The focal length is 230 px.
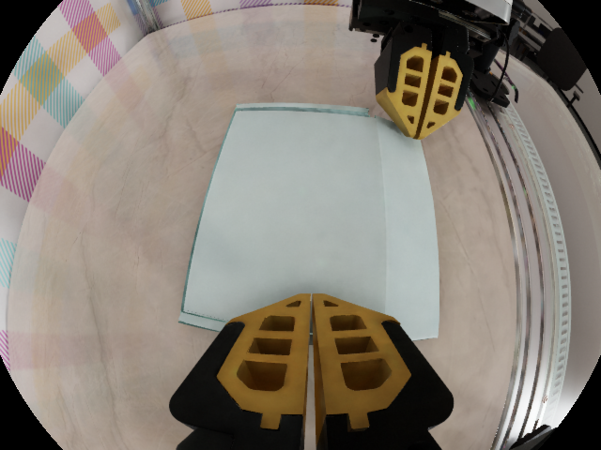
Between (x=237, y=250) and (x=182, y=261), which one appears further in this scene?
(x=182, y=261)

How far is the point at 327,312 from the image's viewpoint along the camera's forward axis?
70 mm

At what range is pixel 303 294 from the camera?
0.087 meters

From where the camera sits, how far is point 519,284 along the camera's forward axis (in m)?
0.134

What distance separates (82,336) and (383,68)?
0.342 metres

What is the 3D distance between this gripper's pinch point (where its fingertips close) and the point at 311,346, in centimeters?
5.8

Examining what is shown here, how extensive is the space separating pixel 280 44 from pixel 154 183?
26.4cm

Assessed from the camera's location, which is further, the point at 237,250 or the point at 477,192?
the point at 477,192

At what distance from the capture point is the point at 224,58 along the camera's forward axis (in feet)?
0.822

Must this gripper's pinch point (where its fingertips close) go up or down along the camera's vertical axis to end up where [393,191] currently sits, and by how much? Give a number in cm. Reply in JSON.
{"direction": "up", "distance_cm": 5.3}

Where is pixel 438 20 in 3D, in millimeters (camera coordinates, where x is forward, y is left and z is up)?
(75, -81, 121)

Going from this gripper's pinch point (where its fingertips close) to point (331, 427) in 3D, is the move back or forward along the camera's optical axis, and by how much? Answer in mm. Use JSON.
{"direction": "back", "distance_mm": 67}

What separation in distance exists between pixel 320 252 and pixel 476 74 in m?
0.366

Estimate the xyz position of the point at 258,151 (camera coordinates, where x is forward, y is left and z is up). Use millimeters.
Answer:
(134, 26, 46)

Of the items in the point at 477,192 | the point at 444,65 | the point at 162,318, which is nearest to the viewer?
the point at 444,65

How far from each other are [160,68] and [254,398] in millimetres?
438

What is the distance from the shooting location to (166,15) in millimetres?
378

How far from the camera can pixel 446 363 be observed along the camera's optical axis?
11.9 centimetres

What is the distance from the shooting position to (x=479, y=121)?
0.201 m

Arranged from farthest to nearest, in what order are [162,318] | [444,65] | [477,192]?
[477,192], [162,318], [444,65]

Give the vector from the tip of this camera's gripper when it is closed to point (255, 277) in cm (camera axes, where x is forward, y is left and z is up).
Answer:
(1.4, 2.6, 0.8)

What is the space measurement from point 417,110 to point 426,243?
84mm

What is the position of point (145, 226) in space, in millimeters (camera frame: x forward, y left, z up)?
(163, 134, -1)

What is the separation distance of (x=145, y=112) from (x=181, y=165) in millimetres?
137

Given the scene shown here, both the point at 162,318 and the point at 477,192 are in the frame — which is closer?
the point at 162,318

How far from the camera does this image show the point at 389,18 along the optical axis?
8.9 cm

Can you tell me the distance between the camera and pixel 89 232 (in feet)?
0.538
